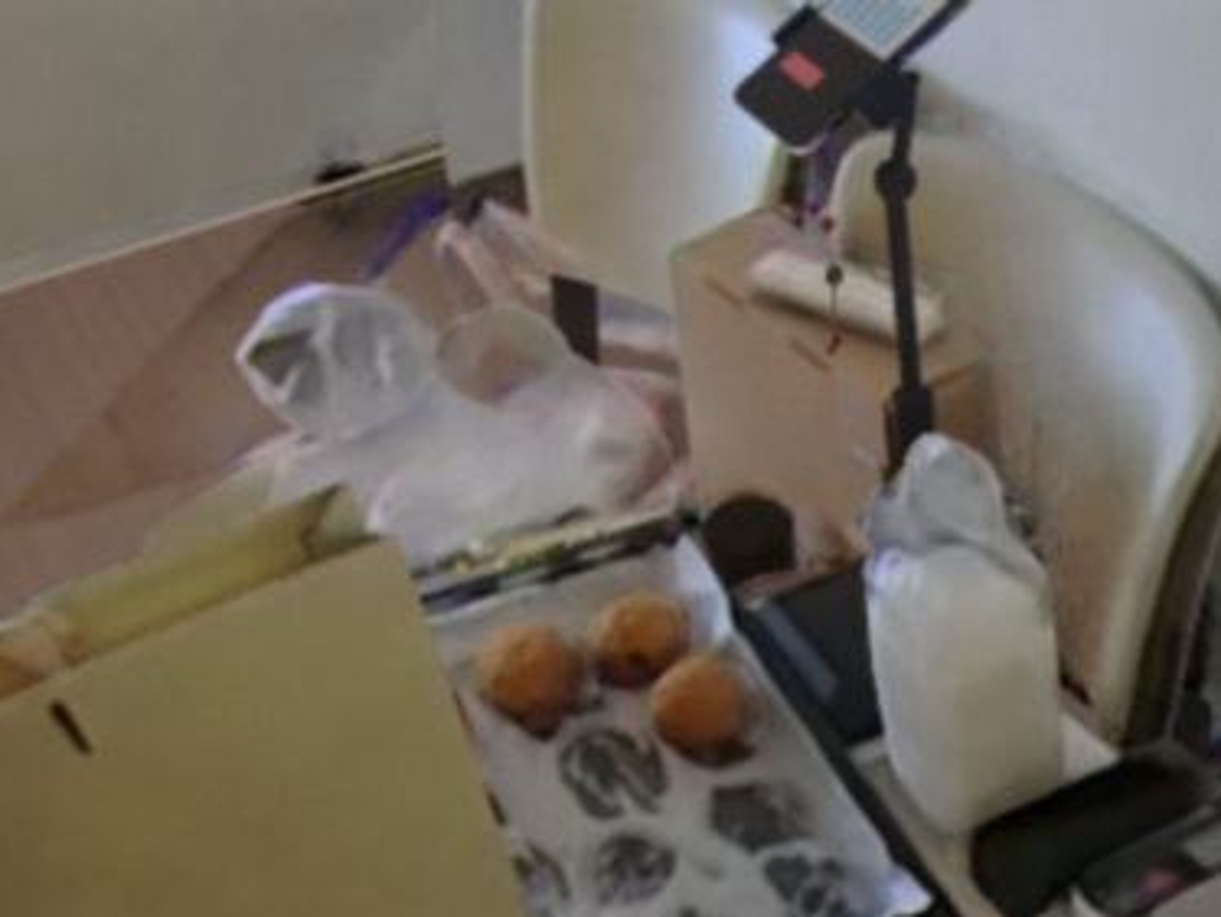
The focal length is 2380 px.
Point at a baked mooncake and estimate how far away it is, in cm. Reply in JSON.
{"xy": [710, 732], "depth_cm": 123.9}
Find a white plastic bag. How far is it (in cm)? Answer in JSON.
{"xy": [932, 660], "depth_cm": 112.9}
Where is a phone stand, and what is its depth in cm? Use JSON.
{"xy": [863, 63], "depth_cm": 109.5}
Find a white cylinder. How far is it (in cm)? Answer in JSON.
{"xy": [768, 272], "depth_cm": 155.0}
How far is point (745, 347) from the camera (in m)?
1.573
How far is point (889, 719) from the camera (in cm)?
120.1
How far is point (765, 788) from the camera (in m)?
1.238
